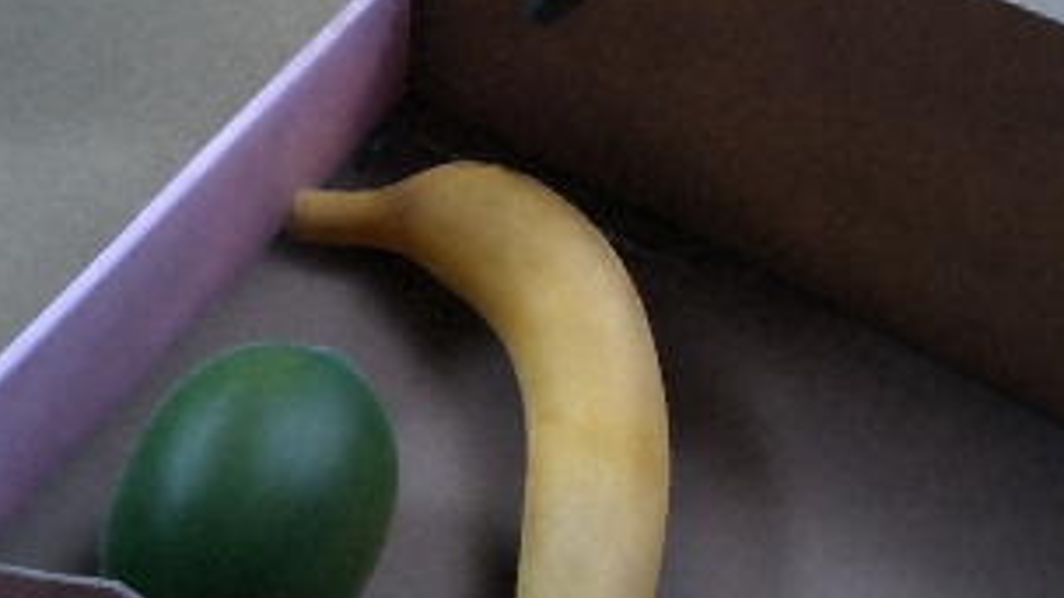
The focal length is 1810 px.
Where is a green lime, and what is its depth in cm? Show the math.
Position in the image: (288, 508)
Endpoints: (147, 419), (377, 561)
Size in the image = sqrt((377 - 147)**2 + (561 - 419)**2) = 270 px
Actual size ~ 5.6 cm
Depth = focal length * actual size / size in the image = 1810 * 5.6 / 270 = 37.5 cm
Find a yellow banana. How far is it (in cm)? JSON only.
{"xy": [614, 431], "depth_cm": 39.9}
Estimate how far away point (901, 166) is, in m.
0.43
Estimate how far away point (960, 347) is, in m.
0.45
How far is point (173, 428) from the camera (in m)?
0.37
